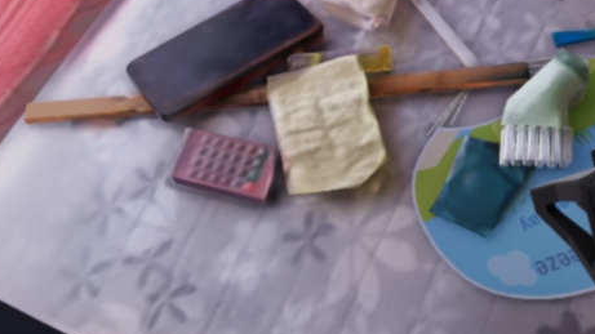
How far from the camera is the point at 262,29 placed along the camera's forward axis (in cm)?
78.8

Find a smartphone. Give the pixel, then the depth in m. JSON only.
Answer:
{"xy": [272, 30], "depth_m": 0.785}

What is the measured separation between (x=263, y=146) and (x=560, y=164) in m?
0.231

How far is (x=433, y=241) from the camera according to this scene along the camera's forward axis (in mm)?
669

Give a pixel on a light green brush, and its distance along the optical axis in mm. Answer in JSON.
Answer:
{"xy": [537, 102], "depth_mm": 691}

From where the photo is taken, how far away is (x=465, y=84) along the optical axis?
726 mm

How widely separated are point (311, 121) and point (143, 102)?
6.03 inches

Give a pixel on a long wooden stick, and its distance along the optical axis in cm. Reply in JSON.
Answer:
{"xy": [435, 76], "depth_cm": 73.6}

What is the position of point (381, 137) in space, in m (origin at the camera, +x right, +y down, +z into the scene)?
(0.066, -0.023, 0.705)

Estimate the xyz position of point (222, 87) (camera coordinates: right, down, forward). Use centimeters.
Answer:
(-6.3, -6.7, 75.6)

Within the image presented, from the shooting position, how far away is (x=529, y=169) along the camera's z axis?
0.685 m

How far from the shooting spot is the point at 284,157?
706 millimetres

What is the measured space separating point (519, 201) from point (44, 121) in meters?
0.406

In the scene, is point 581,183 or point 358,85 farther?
point 358,85

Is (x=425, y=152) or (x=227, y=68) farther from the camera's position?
(x=227, y=68)

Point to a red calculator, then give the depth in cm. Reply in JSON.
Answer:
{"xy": [221, 170], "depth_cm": 72.0}

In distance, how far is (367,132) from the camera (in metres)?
0.706

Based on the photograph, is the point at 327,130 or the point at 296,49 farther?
the point at 296,49

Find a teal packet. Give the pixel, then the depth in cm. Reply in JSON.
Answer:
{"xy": [480, 205], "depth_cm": 67.3}

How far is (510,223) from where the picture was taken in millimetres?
667

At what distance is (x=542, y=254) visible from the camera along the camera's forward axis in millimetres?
651

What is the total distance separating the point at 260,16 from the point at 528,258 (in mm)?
319

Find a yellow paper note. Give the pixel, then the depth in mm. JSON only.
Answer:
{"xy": [315, 132], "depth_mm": 715}
